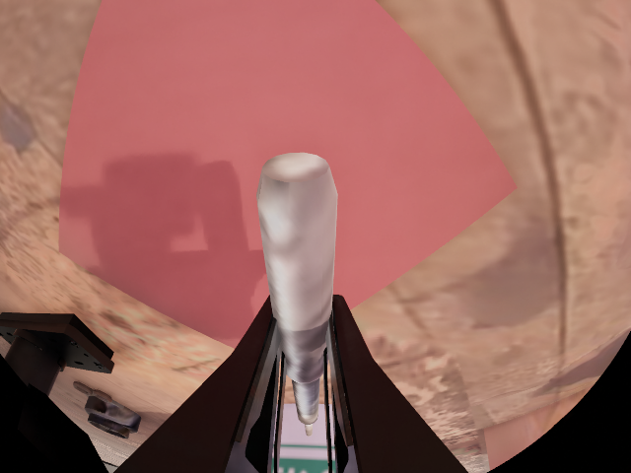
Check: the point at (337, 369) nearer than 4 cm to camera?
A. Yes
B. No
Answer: B. No
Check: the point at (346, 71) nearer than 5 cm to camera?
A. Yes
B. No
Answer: B. No
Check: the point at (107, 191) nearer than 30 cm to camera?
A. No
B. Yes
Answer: B. Yes
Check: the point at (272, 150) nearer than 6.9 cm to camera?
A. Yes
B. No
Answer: B. No
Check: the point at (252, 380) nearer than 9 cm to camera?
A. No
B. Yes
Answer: B. Yes
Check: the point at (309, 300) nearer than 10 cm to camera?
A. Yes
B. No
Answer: A. Yes
